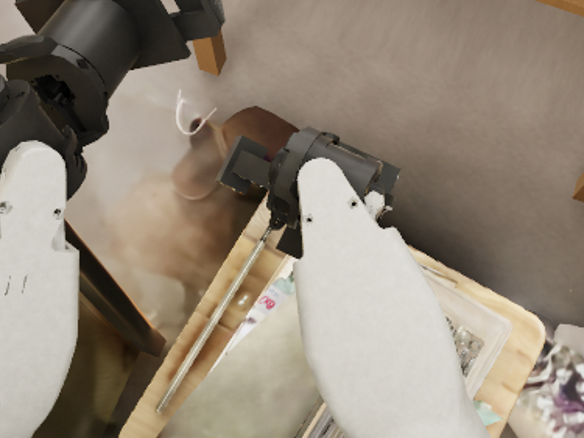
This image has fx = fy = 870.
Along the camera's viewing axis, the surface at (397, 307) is 52.8 centimeters out.
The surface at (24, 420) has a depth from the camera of 50.8 centimeters.
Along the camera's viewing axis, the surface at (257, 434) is 75.9 centimeters out.
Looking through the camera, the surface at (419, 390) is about 52.5 centimeters away.
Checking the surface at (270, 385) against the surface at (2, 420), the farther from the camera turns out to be the surface at (270, 385).
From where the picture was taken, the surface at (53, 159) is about 46.6 centimeters away.
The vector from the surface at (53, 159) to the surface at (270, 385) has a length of 37.1 centimeters.
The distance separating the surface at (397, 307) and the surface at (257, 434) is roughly 28.4 centimeters.
